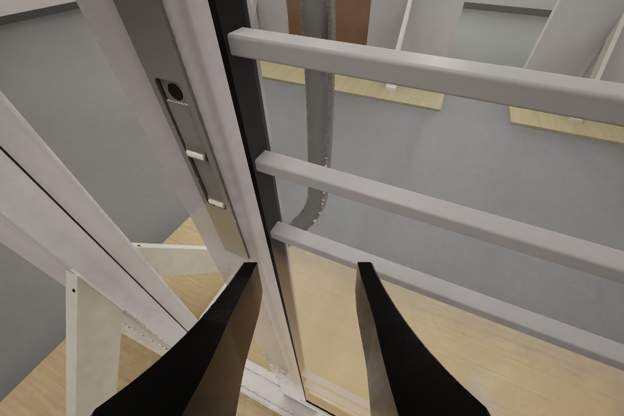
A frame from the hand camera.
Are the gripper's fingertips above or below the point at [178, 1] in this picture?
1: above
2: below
2

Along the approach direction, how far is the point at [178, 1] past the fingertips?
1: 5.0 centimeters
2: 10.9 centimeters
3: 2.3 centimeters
1

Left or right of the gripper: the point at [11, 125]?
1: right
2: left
2

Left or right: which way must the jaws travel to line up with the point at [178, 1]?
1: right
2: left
2

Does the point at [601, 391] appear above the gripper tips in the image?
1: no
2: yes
1

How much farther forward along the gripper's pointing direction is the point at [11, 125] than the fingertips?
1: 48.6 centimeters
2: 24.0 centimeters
2

